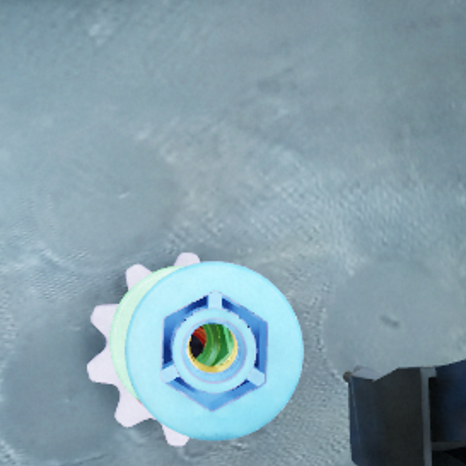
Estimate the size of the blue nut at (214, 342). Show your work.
Real span ≈ 3.4 cm
Edge pixels: (214, 261), (214, 440)
Span in pixels = 440 - 261 = 179 px
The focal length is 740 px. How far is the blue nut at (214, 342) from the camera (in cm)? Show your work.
Distance from the camera = focal length · real span / span in pixels = 740 · 3.4 / 179 = 14.1 cm
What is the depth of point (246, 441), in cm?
21.5
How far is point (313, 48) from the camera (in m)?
0.220
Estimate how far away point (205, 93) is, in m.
0.220
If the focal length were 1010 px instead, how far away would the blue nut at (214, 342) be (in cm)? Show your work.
Distance from the camera = focal length · real span / span in pixels = 1010 · 3.4 / 179 = 19.2 cm
